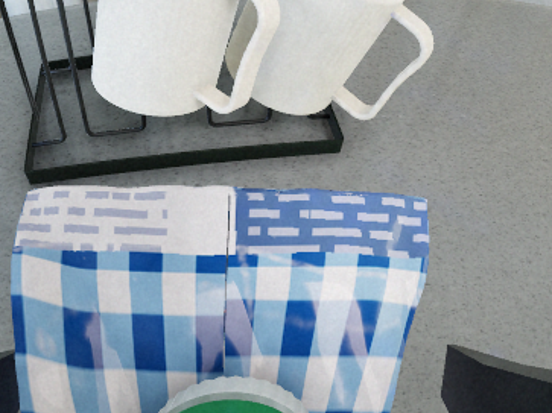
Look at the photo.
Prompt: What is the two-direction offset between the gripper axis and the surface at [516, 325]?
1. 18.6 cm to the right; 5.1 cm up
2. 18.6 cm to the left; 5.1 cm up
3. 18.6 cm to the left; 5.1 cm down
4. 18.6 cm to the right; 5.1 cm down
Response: 4.

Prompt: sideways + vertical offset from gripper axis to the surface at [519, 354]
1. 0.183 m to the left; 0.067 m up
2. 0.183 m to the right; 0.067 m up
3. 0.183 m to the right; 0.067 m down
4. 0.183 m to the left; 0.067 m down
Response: 3.

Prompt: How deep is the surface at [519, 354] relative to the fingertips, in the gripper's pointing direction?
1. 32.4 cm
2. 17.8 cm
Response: 2.

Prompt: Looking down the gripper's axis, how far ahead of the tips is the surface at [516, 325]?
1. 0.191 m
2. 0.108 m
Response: 1.

